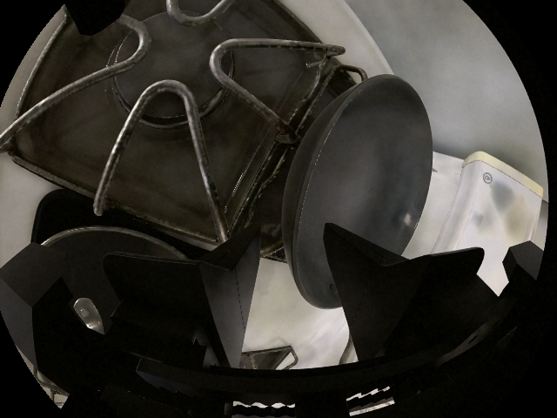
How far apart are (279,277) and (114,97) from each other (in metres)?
0.244

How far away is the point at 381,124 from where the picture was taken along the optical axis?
176 millimetres

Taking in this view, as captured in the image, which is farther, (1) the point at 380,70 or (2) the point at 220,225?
(1) the point at 380,70

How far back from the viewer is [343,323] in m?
0.350

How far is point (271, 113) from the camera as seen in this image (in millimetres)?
121

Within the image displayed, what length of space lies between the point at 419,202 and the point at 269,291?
0.713 feet

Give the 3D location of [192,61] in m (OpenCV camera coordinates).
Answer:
(-0.056, -0.096, 0.100)

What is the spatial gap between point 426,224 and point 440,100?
21.7cm

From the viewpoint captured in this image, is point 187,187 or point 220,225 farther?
point 187,187

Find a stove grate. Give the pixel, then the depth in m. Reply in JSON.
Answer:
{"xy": [363, 74], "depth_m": 0.154}

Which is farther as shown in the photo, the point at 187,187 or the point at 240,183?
the point at 240,183

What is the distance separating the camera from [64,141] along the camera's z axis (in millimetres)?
89

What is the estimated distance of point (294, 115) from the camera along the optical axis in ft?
0.555

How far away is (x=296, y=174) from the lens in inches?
4.06

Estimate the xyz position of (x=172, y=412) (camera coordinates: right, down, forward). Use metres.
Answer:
(-0.010, 0.019, 0.010)

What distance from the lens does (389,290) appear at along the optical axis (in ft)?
0.168

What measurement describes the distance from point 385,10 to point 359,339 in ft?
1.025

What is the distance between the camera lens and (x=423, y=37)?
142mm
